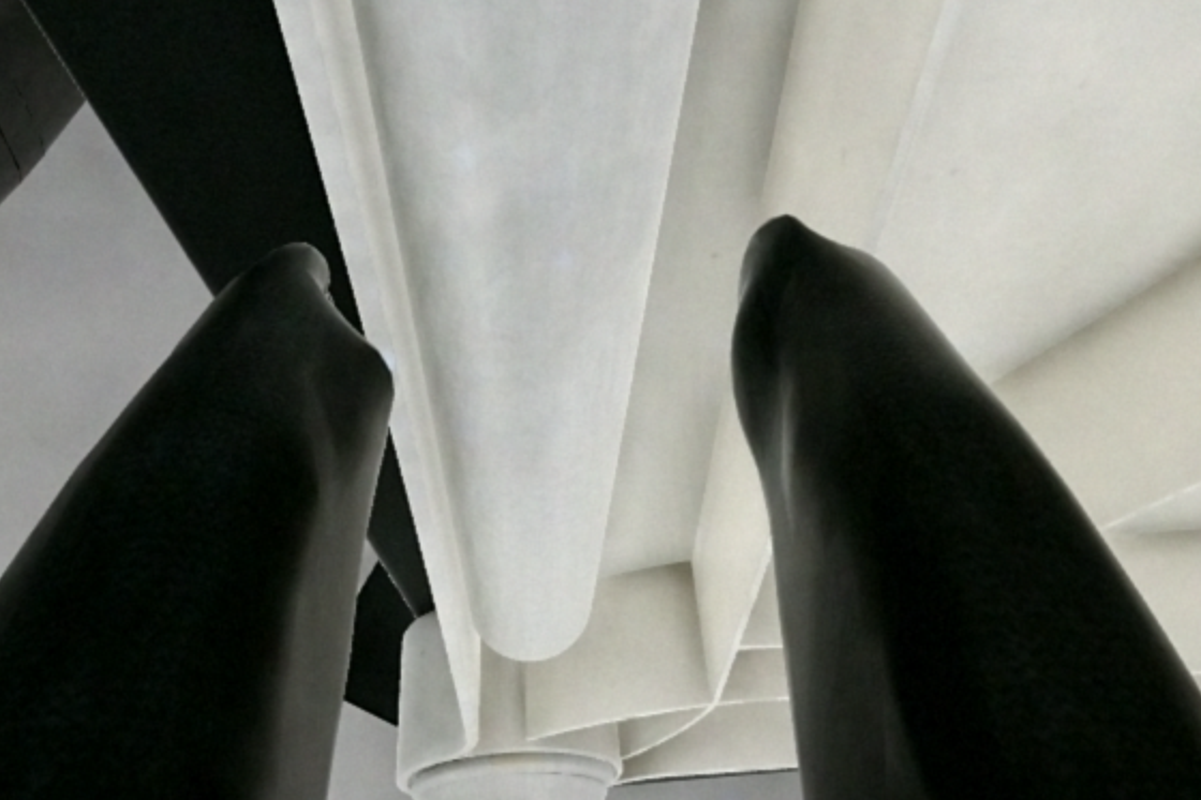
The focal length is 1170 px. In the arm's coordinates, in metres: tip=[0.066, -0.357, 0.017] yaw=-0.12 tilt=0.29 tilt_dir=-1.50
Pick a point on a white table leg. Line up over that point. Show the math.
White table leg: pixel (567, 28)
Spot straight below the gripper: (548, 157)
Gap right in the image ≈ 0.002 m
Gap up in the image ≈ 0.017 m
Image right, in the arm's axes = (cos(yaw), sin(yaw)) = (cos(-0.12), sin(-0.12)) = (0.993, -0.120)
Image up, in the arm's axes = (-sin(yaw), cos(yaw)) = (0.120, 0.993)
Move = gap right × image right + gap up × image up = 0.002 × (0.993, -0.120) + 0.017 × (0.120, 0.993) = (0.004, 0.017) m
Target = tip + move = (0.066, -0.357) + (0.004, 0.017) = (0.070, -0.340) m
Distance to move = √(0.004² + 0.017²) = 0.017 m
Already lined up (within 0.02 m)? 0.017 < 0.02, so yes
